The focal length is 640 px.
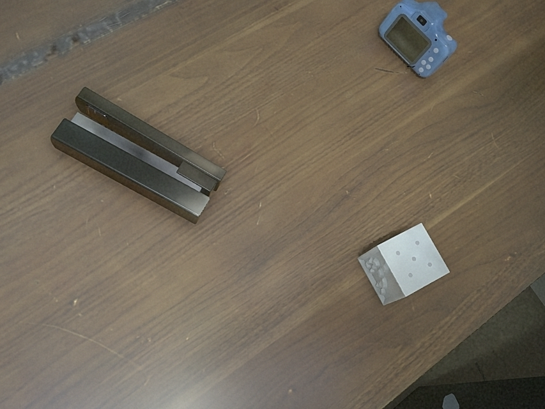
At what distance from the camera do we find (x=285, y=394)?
0.586m

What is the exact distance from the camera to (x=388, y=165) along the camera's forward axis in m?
0.684

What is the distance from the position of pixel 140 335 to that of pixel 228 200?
0.505 ft

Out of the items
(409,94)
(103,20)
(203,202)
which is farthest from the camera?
(409,94)

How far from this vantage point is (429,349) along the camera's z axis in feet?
2.074

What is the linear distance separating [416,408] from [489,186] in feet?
2.686

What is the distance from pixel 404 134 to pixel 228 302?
269 millimetres

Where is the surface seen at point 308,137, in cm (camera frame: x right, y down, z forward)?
(3.7, -7.0, 67.1)

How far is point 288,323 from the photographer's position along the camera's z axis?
1.991 feet

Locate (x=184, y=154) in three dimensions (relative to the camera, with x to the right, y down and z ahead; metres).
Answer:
(-0.082, -0.046, 0.596)

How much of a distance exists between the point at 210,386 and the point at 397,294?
0.192 m

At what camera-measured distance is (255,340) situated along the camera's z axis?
1.950 feet

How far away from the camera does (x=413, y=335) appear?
0.632 m

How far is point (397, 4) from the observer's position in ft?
2.266

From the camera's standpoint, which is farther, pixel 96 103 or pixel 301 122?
pixel 301 122

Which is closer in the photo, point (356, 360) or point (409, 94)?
point (356, 360)

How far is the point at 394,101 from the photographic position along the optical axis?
27.95 inches
